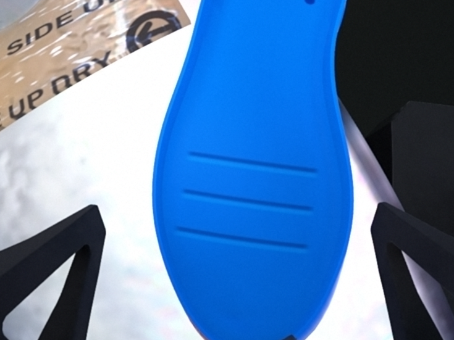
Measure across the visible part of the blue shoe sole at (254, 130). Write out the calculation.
Real size ~ 7.9 cm
Edges: (160, 132), (343, 129)
Size in pixels = sqrt((343 - 160)**2 + (132 - 129)**2) = 183 px
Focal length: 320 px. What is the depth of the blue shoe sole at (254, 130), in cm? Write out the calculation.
Depth = focal length * real size / size in pixels = 320 * 7.9 / 183 = 13.8 cm
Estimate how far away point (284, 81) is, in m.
0.147
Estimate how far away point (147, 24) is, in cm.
17.2
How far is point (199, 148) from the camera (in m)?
0.144
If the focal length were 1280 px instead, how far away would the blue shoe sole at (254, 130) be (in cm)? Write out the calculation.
Depth = focal length * real size / size in pixels = 1280 * 7.9 / 183 = 55.3 cm
